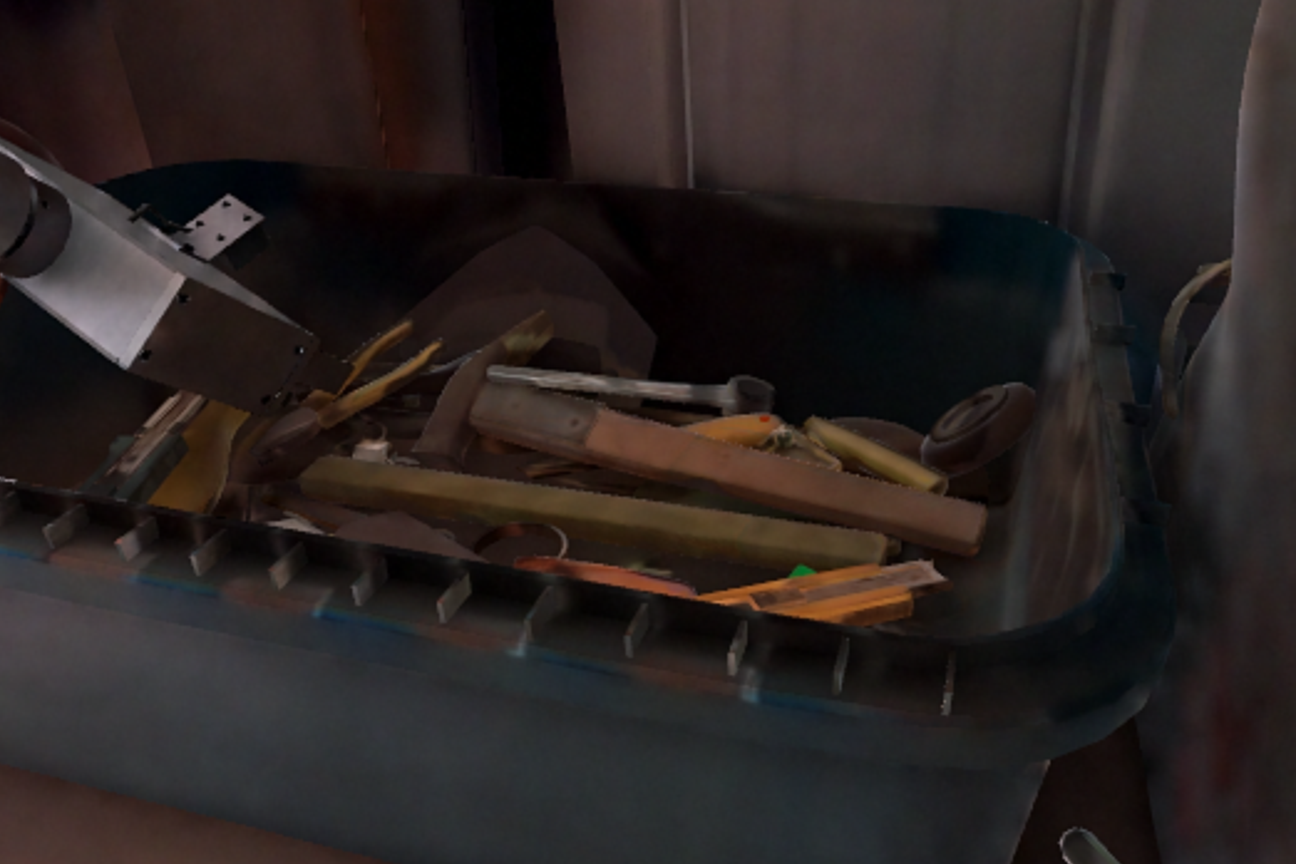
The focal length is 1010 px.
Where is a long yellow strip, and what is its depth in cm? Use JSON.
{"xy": [517, 502], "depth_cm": 51.9}
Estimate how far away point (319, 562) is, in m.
0.287
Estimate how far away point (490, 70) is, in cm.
65.7
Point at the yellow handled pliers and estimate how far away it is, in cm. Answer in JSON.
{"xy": [301, 425], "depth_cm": 58.6}
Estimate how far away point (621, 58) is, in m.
0.598
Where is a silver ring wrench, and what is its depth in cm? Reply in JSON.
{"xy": [746, 388], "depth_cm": 62.6}
